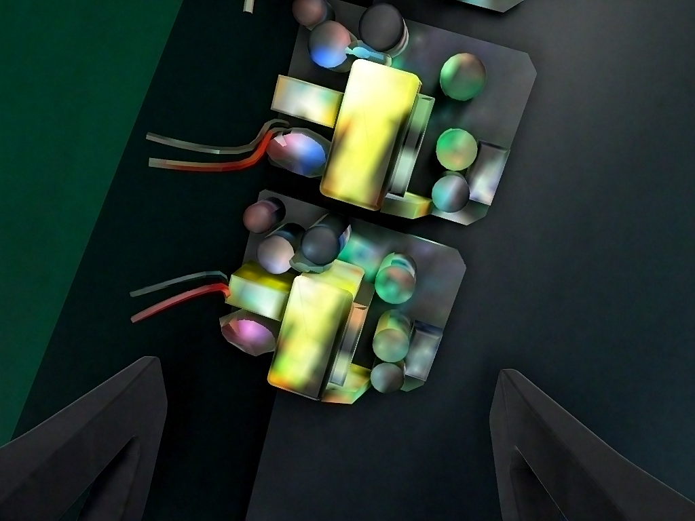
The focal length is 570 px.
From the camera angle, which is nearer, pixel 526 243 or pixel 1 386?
pixel 526 243

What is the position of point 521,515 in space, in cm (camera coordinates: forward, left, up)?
(9.6, -2.9, -4.3)

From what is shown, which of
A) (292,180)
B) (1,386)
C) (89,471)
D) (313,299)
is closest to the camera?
(89,471)

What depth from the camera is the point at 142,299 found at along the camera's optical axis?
145 mm

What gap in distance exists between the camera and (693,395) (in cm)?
12.3

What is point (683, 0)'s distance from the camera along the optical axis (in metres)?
0.105

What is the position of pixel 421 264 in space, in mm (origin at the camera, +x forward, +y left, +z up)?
(123, -16, -1)

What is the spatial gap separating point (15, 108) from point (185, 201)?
4.9 cm

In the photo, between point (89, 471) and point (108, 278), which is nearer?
point (89, 471)

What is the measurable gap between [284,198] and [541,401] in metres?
0.066

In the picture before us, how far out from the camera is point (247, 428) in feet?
0.490

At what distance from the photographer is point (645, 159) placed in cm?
11.3

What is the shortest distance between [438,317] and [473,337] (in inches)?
0.40

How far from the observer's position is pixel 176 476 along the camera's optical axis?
0.157 meters

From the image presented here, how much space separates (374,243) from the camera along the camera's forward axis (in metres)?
0.123

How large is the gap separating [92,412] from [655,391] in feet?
0.372

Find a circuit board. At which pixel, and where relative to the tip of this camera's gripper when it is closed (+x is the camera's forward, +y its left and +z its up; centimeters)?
(352, 321), offset (-0.1, -0.5, 1.3)

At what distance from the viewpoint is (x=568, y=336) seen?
0.125m
